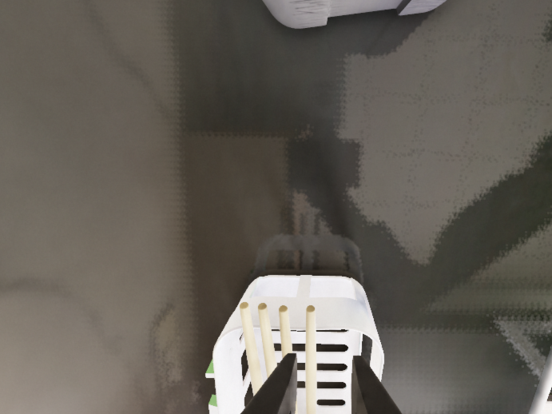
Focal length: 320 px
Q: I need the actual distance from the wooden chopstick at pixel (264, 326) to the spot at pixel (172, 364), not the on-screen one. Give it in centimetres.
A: 15.5 centimeters
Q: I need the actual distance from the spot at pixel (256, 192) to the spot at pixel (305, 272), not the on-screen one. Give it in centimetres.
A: 7.0 centimeters
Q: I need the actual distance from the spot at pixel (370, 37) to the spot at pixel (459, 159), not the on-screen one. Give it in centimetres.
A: 9.5 centimeters
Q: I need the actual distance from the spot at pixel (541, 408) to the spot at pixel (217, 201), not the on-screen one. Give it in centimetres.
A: 33.0 centimeters
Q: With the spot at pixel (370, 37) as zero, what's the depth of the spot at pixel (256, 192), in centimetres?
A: 4.0 centimeters
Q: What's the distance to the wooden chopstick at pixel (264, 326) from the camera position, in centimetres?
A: 16.4 centimeters
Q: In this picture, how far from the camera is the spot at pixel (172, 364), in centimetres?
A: 27.8 centimeters
